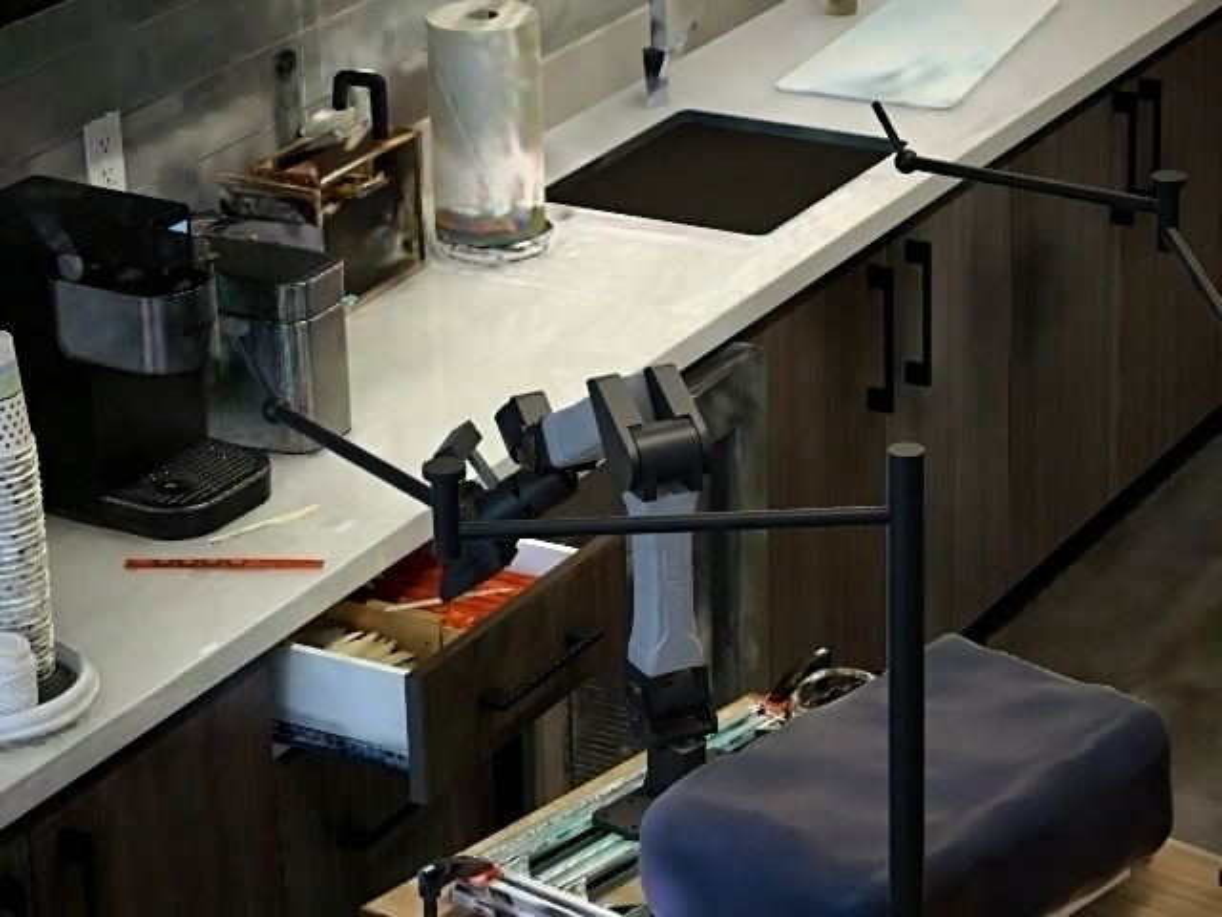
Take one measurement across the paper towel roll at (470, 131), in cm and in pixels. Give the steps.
Real size ≈ 14.6 cm
Opposite edges: (431, 133), (541, 129)
Size in the image = √((541 - 431)² + (133 - 129)²) = 110 px
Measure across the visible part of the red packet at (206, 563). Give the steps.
Real size ≈ 22.2 cm
Opposite edges: (126, 563), (324, 563)
Size in the image = 324 - 126 = 198 px
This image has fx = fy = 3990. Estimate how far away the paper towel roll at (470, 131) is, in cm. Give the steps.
Depth = focal length · real size / size in the image = 3990 · 14.6 / 110 = 529.6 cm
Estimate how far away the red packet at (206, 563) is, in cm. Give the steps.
Depth = focal length · real size / size in the image = 3990 · 22.2 / 198 = 447.4 cm
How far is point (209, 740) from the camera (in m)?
4.289
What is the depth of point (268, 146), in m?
5.252
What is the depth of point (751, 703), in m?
4.413
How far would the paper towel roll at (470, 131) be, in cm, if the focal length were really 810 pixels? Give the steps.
Depth = focal length · real size / size in the image = 810 · 14.6 / 110 = 107.5 cm
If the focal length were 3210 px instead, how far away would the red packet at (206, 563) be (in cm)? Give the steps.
Depth = focal length · real size / size in the image = 3210 · 22.2 / 198 = 359.9 cm
